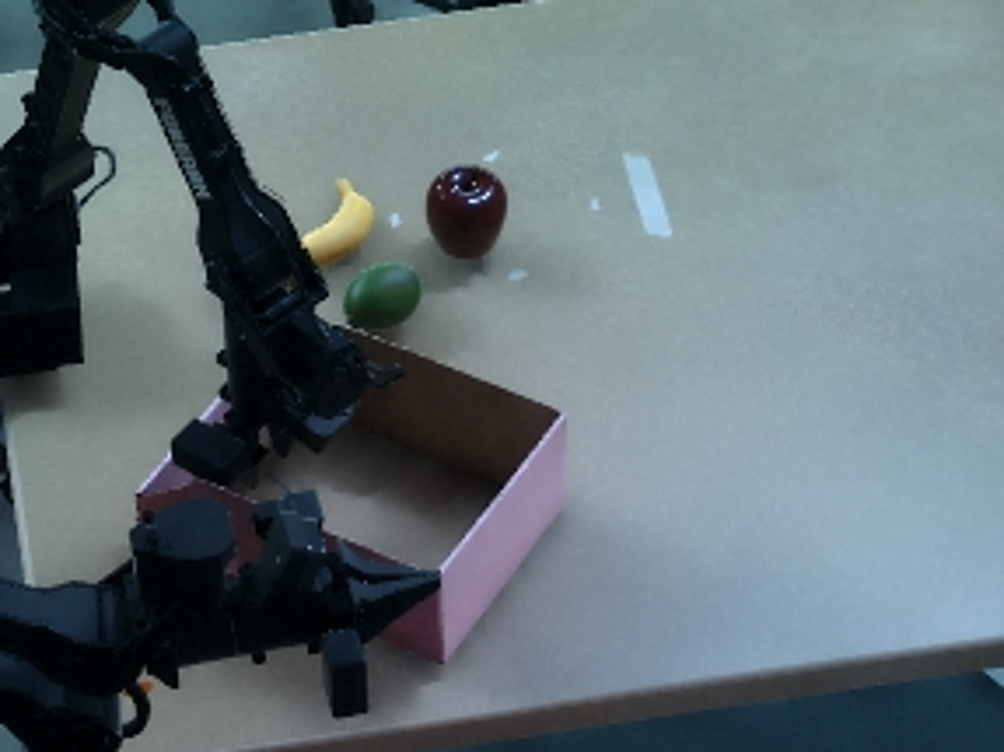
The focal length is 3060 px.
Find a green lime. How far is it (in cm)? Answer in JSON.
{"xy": [390, 288], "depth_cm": 276.0}
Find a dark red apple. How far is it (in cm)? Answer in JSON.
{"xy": [477, 218], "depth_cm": 279.4}
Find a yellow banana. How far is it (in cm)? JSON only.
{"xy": [337, 236], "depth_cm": 284.3}
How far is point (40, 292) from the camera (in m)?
2.745
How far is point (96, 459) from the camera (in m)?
2.718
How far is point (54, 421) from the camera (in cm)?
275.4
